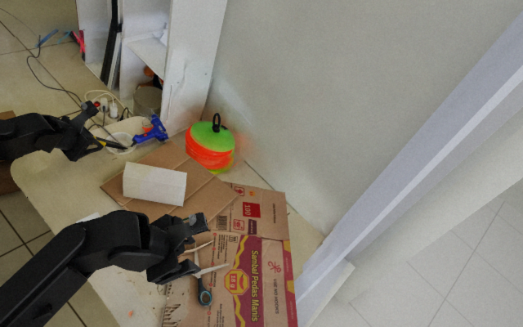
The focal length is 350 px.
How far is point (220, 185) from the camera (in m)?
0.982
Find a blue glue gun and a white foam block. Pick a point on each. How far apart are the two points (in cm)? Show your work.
Blue glue gun: pixel (158, 133), depth ≈ 101.9 cm
White foam block: pixel (143, 187), depth ≈ 85.7 cm
Offset in the image plane ≈ 14.6 cm
Depth offset = 101.9 - 85.7 = 16.2 cm
Distance = √(offset in the image plane² + depth offset²) = √(14.6² + 16.2²) = 21.8 cm
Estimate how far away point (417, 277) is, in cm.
156.6
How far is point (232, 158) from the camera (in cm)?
133.0
